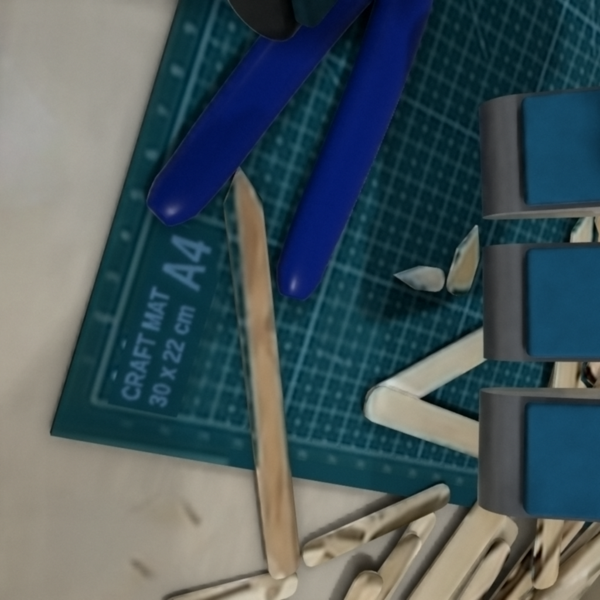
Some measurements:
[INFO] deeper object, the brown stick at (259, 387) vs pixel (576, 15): Pixel (576, 15).
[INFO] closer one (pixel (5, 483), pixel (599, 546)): Pixel (5, 483).
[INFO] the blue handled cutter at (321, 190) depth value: 15.4cm.
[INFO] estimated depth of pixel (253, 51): 14.2cm.
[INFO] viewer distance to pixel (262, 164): 15.5cm.
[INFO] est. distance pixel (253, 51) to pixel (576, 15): 11.5cm.
